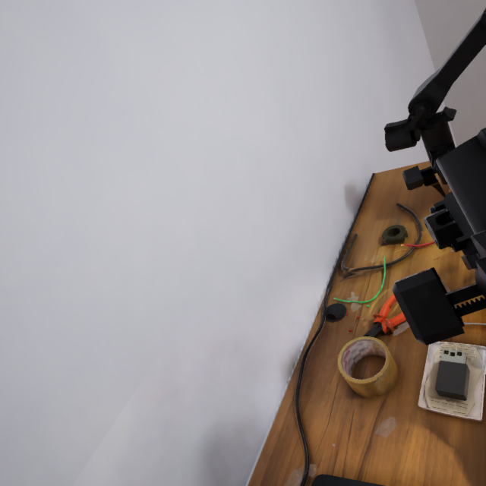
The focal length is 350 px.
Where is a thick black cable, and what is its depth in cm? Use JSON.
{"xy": [361, 268], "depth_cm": 83.9}
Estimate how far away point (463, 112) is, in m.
2.064
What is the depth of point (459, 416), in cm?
52.6
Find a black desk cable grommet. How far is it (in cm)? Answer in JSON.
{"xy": [338, 313], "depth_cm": 80.7}
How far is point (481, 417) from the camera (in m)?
0.510
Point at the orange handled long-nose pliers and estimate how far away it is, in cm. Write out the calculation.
Pixel: (380, 323)
Opposite edges: (377, 313), (394, 330)
Span in pixels = sqrt((394 - 377)**2 + (330 - 313)**2) = 24 px
Real span ~ 4.6 cm
Distance = focal length * real span / span in pixels = 350 * 4.6 / 24 = 67.1 cm
